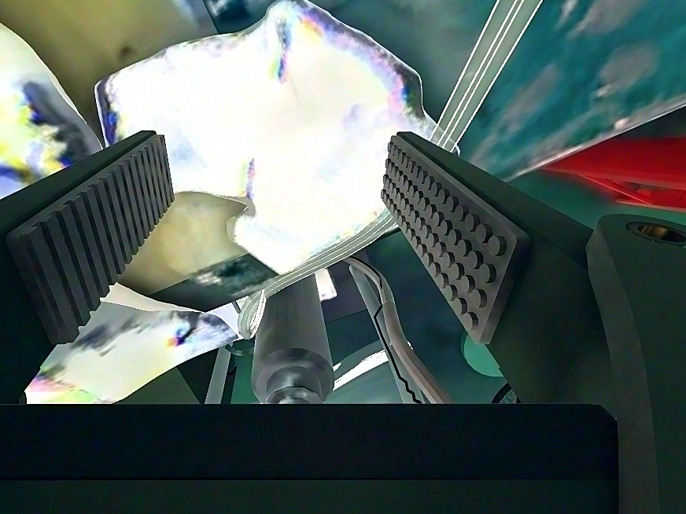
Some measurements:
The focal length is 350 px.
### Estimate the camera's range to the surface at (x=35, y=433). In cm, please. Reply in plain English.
The surface at (x=35, y=433) is at a depth of 2.1 centimetres.

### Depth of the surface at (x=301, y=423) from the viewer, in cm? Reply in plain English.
In camera coordinates, the surface at (x=301, y=423) has a depth of 2.5 centimetres.

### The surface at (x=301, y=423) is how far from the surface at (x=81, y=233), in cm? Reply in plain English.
The surface at (x=81, y=233) and the surface at (x=301, y=423) are 5.7 centimetres apart.

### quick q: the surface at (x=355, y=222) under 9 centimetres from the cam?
No

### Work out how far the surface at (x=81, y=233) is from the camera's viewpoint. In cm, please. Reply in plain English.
From where the picture was taken, the surface at (x=81, y=233) is about 5.6 centimetres away.

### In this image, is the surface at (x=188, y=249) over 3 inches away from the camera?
Yes

